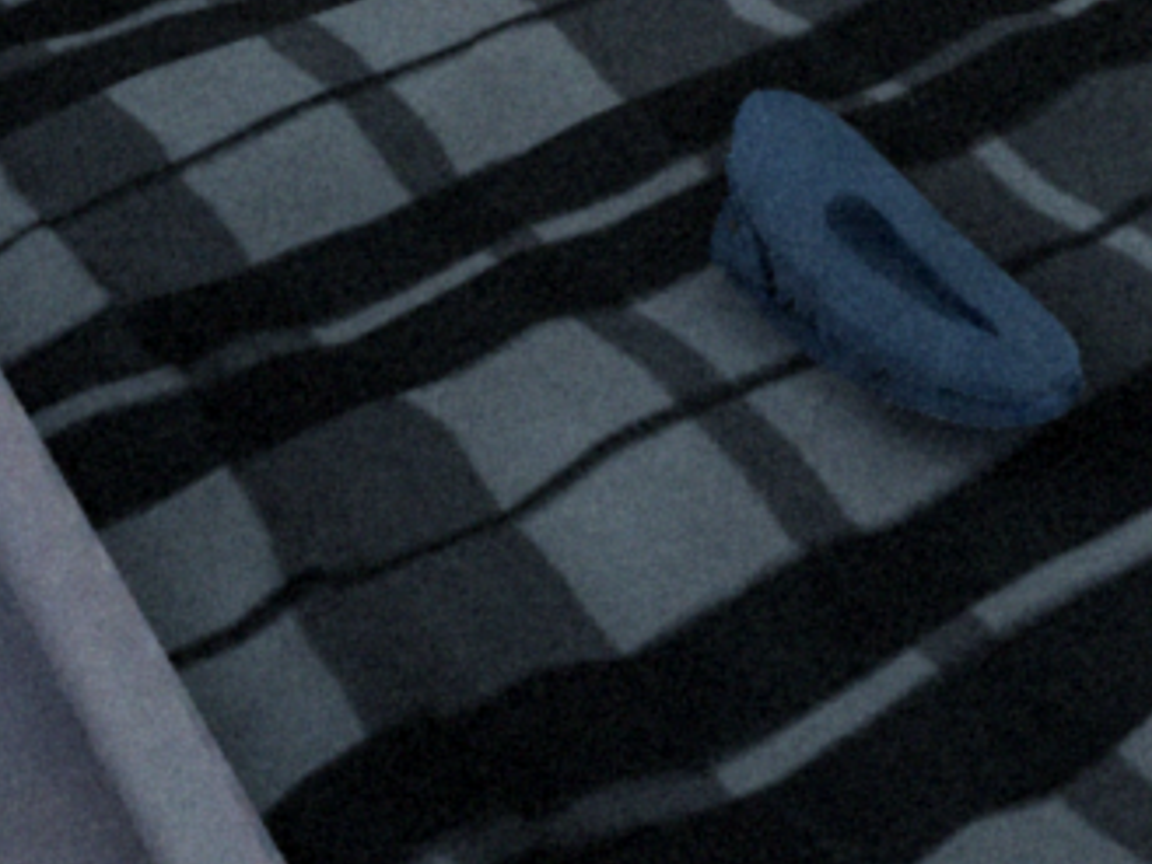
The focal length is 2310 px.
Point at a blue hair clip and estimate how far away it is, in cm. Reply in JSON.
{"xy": [859, 302], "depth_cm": 18.6}
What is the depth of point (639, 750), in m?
0.163
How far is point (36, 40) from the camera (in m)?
0.245
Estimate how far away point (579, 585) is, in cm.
17.6
